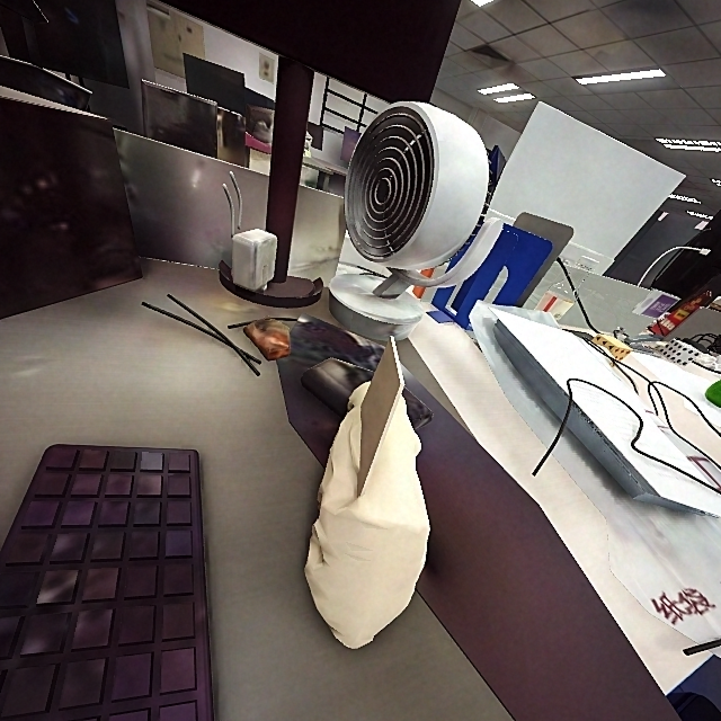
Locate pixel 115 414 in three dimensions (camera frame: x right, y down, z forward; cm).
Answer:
(-20.7, 4.5, 22.6)

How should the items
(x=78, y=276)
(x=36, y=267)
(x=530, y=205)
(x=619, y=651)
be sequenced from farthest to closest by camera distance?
1. (x=530, y=205)
2. (x=78, y=276)
3. (x=36, y=267)
4. (x=619, y=651)

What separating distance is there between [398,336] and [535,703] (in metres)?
0.38

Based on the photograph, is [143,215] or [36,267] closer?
[36,267]

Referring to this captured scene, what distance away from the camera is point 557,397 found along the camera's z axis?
0.38m

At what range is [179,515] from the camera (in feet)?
0.56

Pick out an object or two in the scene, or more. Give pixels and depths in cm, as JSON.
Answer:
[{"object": "white printed bag", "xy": [684, 560], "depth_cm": 25.9}, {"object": "small desk fan", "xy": [426, 232], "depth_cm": 33.3}]

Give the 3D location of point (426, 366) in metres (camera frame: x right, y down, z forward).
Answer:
(0.105, 0.010, 0.426)

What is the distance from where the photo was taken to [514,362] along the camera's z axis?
44.2 centimetres

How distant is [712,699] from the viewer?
83.1 centimetres

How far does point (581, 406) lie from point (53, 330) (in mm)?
584

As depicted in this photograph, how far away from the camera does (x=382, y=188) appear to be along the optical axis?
46.9 centimetres

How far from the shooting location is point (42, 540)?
0.477 ft

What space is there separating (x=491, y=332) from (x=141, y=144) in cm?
59.1

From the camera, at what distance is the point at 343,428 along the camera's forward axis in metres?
0.20

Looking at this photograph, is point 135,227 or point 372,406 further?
point 135,227

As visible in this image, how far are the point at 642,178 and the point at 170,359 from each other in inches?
48.30

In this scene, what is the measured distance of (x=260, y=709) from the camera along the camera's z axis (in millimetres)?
134
